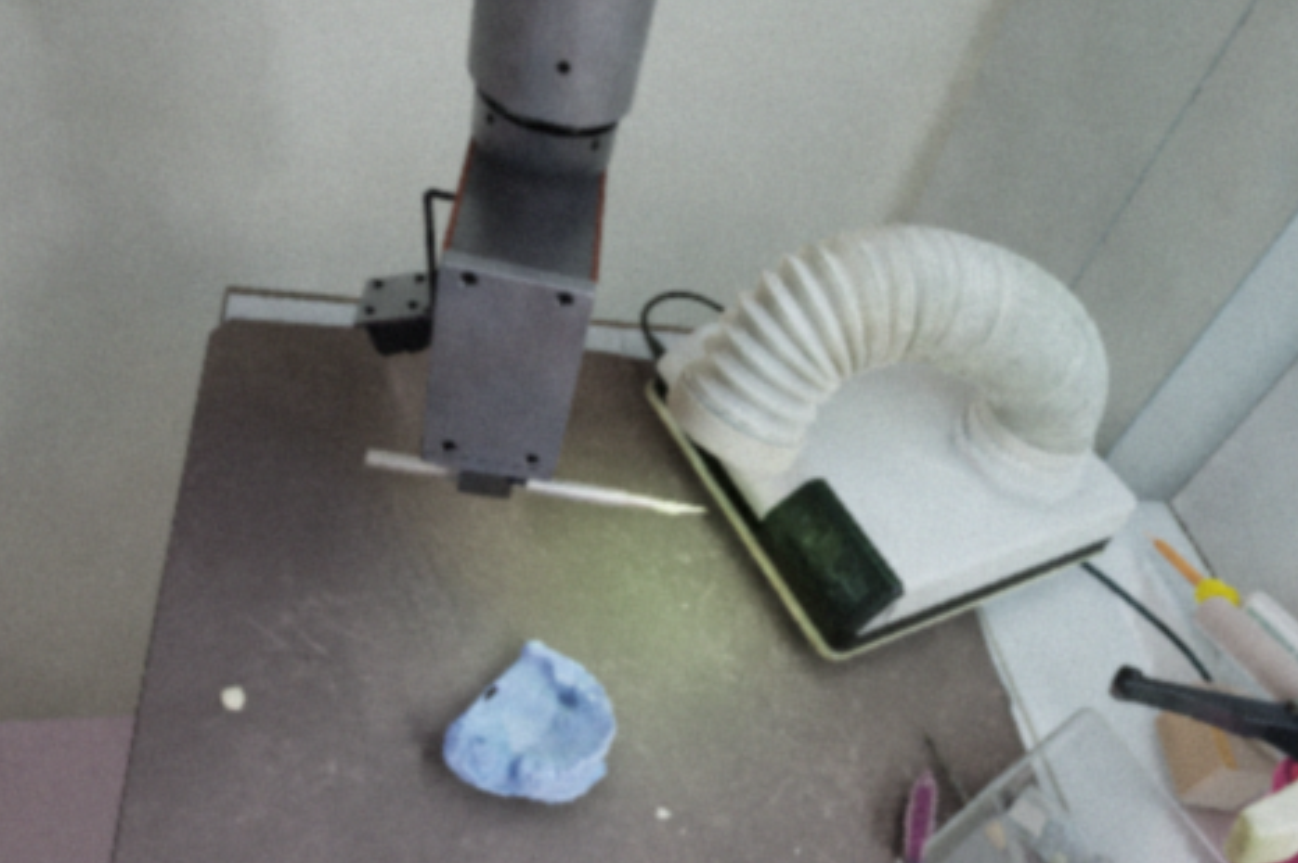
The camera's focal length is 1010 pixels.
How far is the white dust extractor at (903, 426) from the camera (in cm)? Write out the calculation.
True span ≈ 19.9 cm
Endpoints: (735, 526), (1089, 317)
Span in the image = √((1089 - 735)² + (526 - 317)²) = 411 px
Depth = focal length × true span / span in the image = 1010 × 19.9 / 411 = 48.9 cm
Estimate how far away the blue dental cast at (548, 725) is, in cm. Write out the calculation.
True span ≈ 6.2 cm
Endpoints: (490, 791), (592, 677)
Span in the image = √((592 - 490)² + (791 - 677)²) = 153 px
Depth = focal length × true span / span in the image = 1010 × 6.2 / 153 = 40.9 cm
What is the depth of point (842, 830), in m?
0.448
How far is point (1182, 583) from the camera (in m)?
0.638
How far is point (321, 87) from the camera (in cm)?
67.4
